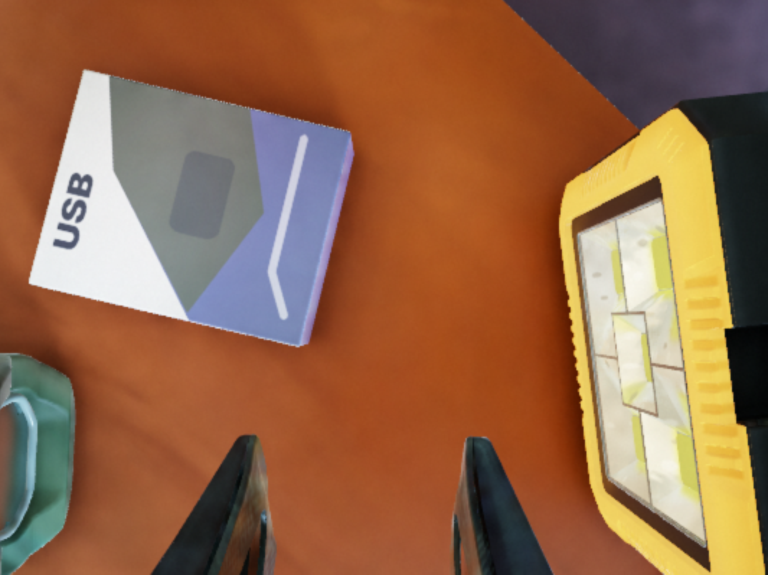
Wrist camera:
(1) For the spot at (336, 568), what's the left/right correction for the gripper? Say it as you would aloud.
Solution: Left: two centimetres
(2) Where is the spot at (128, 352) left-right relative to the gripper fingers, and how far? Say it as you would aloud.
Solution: Left: twelve centimetres
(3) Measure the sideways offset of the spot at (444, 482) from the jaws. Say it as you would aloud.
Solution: Right: three centimetres
